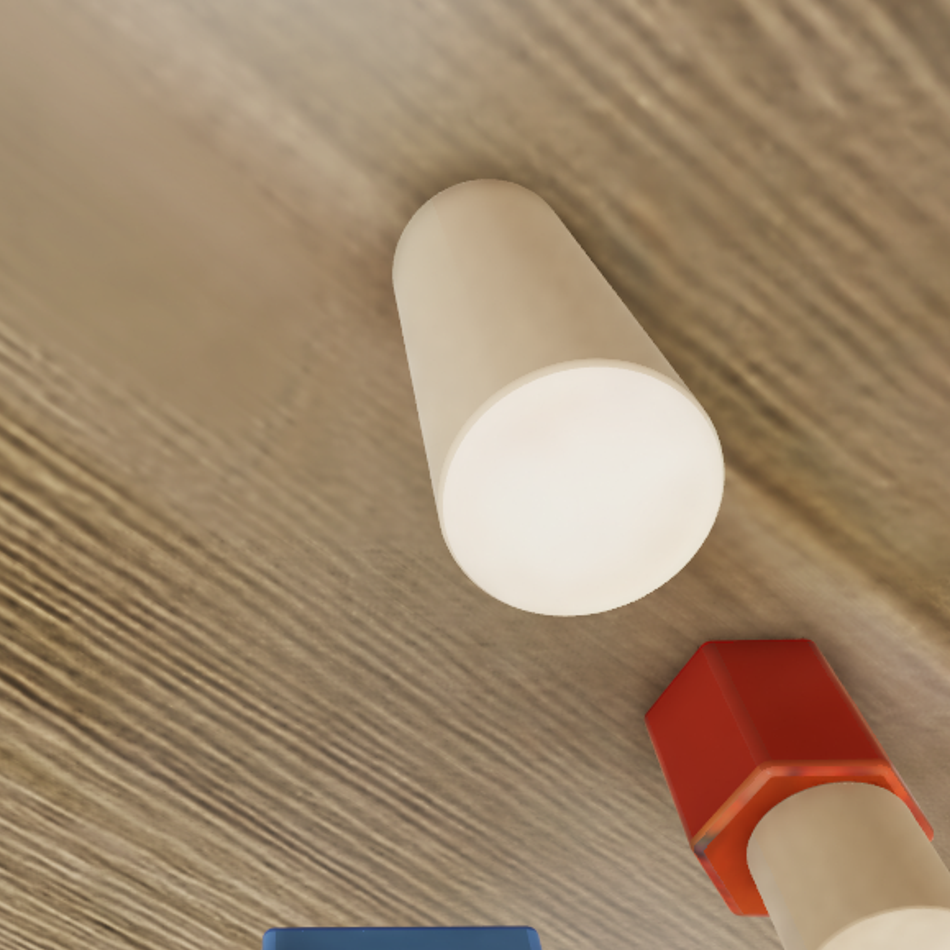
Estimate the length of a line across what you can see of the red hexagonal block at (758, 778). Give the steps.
Actual size ≈ 3.7 cm
Edges: (682, 826), (861, 714)
Apparent size = sqrt((861 - 682)^2 + (826 - 714)^2) = 211 px
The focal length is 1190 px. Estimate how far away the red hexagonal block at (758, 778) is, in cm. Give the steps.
Distance = focal length * actual size / apparent size = 1190 * 3.7 / 211 = 20.9 cm
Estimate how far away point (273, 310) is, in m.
0.203
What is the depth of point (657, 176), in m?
0.190
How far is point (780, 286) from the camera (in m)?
0.199
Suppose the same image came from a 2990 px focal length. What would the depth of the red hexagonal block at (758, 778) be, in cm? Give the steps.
Distance = focal length * actual size / apparent size = 2990 * 3.7 / 211 = 52.4 cm
